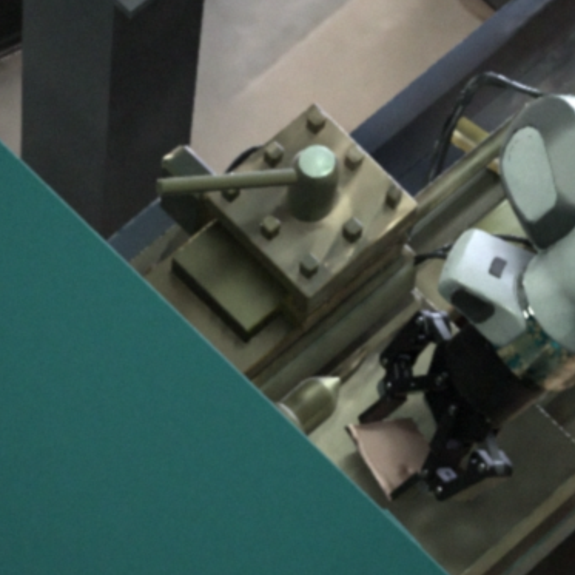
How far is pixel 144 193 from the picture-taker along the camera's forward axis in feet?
11.882

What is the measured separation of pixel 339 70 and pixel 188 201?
1279 mm

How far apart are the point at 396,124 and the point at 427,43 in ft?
2.259

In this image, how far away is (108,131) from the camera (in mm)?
3437

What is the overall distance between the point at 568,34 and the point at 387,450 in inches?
30.15

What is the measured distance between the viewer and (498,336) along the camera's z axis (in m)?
2.713

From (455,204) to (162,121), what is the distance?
498mm

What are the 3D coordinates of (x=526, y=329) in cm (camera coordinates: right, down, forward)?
(16.9, 2.9, 270.1)

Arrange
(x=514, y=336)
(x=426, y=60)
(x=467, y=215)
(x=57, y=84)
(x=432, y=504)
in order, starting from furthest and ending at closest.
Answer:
(x=426, y=60) > (x=57, y=84) > (x=467, y=215) > (x=432, y=504) > (x=514, y=336)

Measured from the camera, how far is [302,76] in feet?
13.351

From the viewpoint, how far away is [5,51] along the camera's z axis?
3.942 metres

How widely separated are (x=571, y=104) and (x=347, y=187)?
191 mm

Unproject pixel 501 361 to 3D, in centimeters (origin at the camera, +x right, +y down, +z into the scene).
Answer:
(15.3, 5.3, 272.9)

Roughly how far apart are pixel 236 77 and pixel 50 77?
0.628m

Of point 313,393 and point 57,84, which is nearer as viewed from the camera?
point 313,393

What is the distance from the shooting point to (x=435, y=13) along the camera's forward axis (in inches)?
162.03

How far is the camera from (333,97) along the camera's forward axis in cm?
406.0

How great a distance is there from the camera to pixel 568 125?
8.800ft

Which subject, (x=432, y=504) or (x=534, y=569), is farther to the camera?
(x=534, y=569)

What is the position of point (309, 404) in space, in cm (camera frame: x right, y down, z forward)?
(1.6, 8.4, 274.3)

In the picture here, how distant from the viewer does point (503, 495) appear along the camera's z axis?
9.513ft

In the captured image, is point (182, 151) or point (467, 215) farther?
point (467, 215)

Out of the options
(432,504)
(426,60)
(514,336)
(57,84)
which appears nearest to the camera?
(514,336)
